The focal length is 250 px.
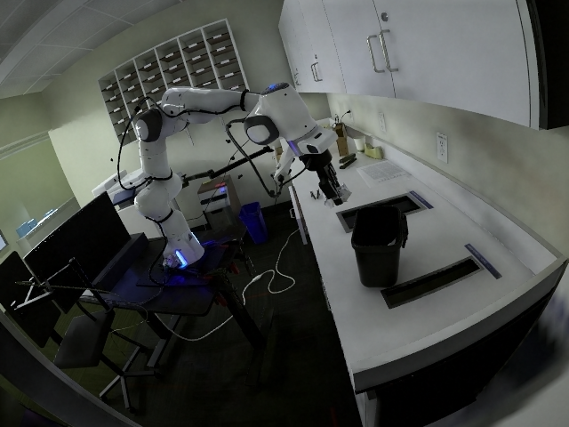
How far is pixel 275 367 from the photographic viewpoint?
1.351 m

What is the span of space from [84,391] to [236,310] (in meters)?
0.858

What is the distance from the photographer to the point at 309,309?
1.705m

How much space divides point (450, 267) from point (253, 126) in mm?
667

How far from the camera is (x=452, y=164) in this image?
2.767 ft

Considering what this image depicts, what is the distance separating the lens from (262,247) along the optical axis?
8.334 ft

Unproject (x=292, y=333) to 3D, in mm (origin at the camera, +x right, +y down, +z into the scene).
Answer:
(56, 795, 1558)

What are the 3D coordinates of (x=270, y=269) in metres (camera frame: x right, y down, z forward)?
(-0.122, 0.493, 2.213)

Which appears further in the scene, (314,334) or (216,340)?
(216,340)

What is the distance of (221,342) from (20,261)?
5.009ft

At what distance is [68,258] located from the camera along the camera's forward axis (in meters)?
0.914

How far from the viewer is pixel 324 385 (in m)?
1.172

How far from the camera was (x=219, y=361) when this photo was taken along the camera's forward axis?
146.6cm

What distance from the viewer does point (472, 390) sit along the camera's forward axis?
680 millimetres

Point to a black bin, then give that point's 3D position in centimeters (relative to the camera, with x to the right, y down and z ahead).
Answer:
[388, 222], at (31.2, 2.8, 71.3)

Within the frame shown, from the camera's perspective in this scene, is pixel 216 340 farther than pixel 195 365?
Yes

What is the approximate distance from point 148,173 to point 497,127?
119.1 centimetres

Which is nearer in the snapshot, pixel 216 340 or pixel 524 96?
pixel 524 96
